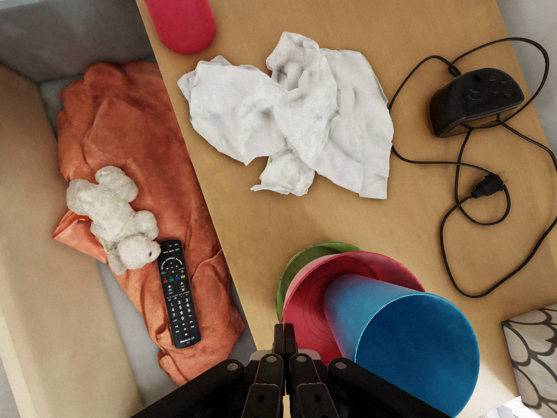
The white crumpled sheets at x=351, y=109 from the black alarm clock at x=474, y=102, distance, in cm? Roughly 13.9 centimetres in a straight line.
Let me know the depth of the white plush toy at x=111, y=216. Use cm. Estimated at 36.7 centimetres.
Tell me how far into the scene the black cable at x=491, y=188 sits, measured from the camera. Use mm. About 289 millimetres from the camera.
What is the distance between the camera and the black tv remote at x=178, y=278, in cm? The camera is 44.1 centimetres from the black tv remote at x=178, y=278.
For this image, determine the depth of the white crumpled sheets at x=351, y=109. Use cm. Estimated at 28.3 centimetres.
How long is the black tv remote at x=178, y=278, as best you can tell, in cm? Roughly 21.5 centimetres.
